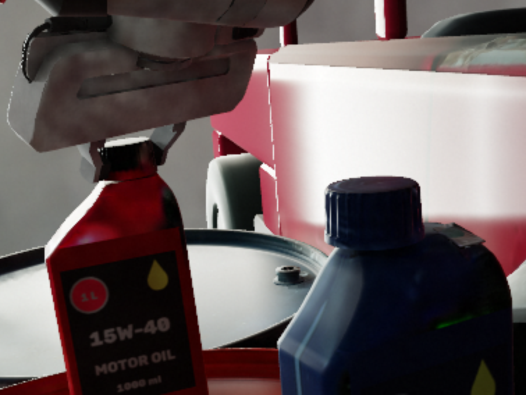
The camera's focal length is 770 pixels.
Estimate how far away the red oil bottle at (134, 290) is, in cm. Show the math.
Actual size ≈ 10.7 cm
Edge pixels: (53, 303), (191, 282)
Size in pixels = sqrt((191 - 53)^2 + (303 - 282)^2) = 140 px
Distance from the camera = focal length * actual size / size in pixels = 770 * 10.7 / 140 = 58.9 cm
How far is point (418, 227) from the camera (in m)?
0.361
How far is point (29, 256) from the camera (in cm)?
120.9
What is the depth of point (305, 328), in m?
0.374
